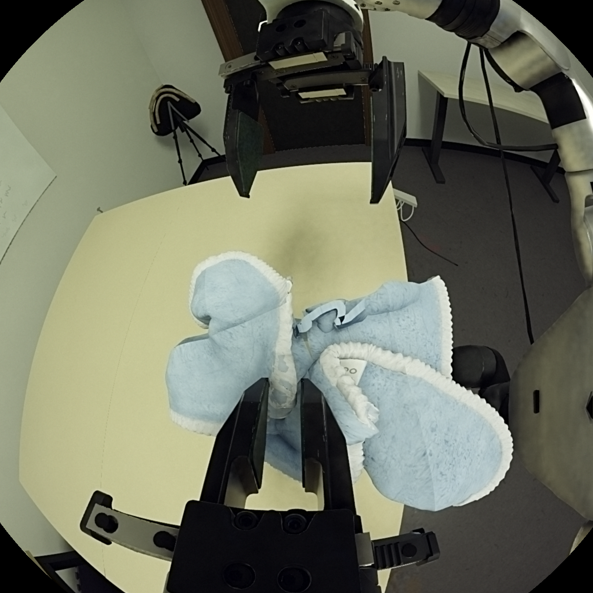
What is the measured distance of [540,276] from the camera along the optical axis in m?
1.07

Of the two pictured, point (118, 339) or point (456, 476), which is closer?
point (456, 476)

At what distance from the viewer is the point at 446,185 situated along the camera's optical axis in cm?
153.5

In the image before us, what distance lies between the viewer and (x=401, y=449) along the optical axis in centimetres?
11.7

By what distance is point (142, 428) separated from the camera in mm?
391

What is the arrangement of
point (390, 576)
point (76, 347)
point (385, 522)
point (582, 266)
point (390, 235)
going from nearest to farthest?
point (582, 266)
point (385, 522)
point (390, 235)
point (76, 347)
point (390, 576)

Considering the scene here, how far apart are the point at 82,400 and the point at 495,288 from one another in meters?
1.81

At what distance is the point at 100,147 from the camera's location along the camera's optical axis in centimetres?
107.9

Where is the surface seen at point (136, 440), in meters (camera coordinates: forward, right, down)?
(0.382, -0.321, 0.284)

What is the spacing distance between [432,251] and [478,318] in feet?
1.51

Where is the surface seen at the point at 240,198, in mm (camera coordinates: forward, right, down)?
(629, -147, -259)

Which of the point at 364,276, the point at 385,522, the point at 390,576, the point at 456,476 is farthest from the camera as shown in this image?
the point at 390,576

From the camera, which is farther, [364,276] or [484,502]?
[484,502]

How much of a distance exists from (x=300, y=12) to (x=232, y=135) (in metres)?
0.08

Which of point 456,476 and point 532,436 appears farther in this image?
point 532,436

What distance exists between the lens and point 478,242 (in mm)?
1272

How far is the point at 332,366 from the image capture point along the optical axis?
12.5cm

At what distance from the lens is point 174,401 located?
14.1 cm

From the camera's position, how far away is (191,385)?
138mm

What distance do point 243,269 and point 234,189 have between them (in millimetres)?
573

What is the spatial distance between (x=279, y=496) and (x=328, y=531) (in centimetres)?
37.2

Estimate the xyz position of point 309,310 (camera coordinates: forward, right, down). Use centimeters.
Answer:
(16.9, 0.9, 0.9)

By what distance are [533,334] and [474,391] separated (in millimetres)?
515
